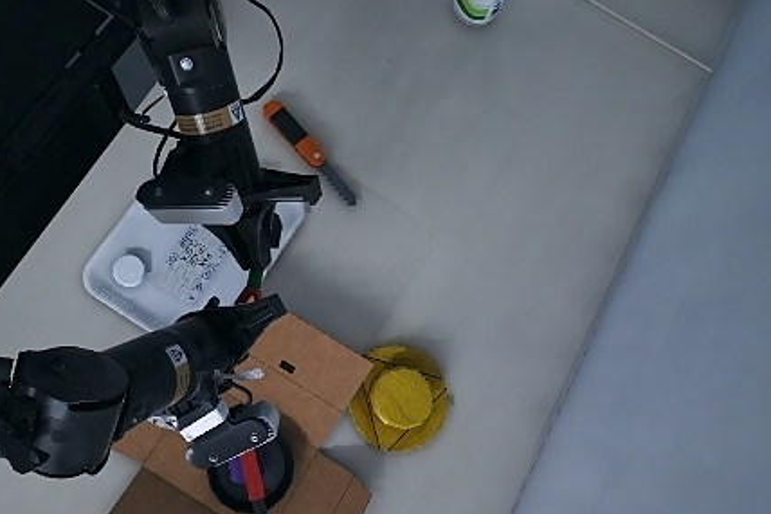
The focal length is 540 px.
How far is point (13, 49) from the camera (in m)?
0.76
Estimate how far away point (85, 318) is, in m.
0.68
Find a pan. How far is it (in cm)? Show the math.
Location: (256, 504)
Edge pixels: (221, 503), (293, 467)
Size in the image = √((293 - 221)² + (503 - 467)²) = 80 px
Actual size ≈ 9.2 cm
Distance = focal length × actual size / size in the image = 540 × 9.2 / 80 = 62.1 cm
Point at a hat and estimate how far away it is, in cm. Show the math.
Location: (391, 415)
Edge pixels: (386, 450), (414, 350)
Size in the image = √((414 - 386)² + (450 - 350)²) = 104 px
Actual size ≈ 13.2 cm
Distance = focal length × actual size / size in the image = 540 × 13.2 / 104 = 68.5 cm
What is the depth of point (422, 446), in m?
0.69
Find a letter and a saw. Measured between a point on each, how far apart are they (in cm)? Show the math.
Letter: pixel (191, 266), depth ≈ 70.0 cm
Saw: pixel (272, 114), depth ≈ 74.0 cm
Offset across the image ≈ 23.3 cm
Depth offset = 74.0 - 70.0 = 4.0 cm
Distance = √(offset across the image² + depth offset²) = √(23.3² + 4.0²) = 23.6 cm
